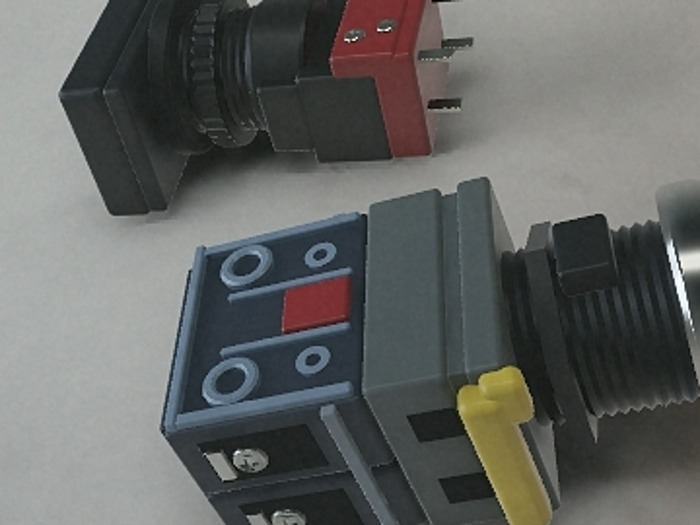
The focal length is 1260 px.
**Depth reading at the push button switch at (x=300, y=387) (millimeters)?**
143 mm

**need distance the push button switch at (x=300, y=387) to the black switch at (x=170, y=96)
(Unit: millimeters)**
82 mm

**Compare the depth of the black switch at (x=170, y=96) and the point at (x=207, y=389). Which is farther?**
The black switch at (x=170, y=96)

**What's the z-distance of the point at (x=82, y=65) from the camera (millimeters)?**
205 mm

**Of the two, the point at (x=378, y=139) and the point at (x=607, y=459), which one is farther back?**
The point at (x=378, y=139)

**Checking: how far is the point at (x=187, y=249) from my camera right now (millimeters)?**
211 mm

